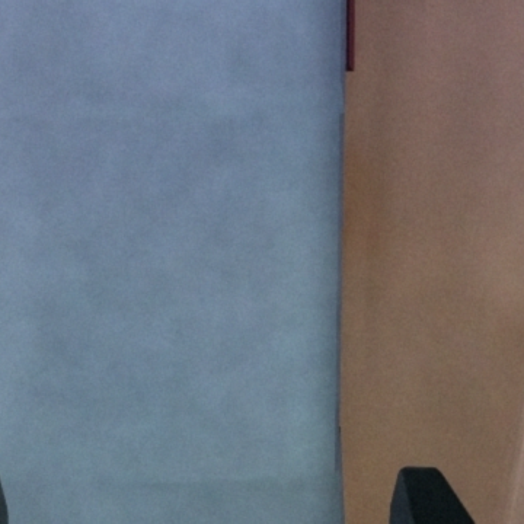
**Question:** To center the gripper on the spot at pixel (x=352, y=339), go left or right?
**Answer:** right

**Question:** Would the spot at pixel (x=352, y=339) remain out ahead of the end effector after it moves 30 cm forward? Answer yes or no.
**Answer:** No.

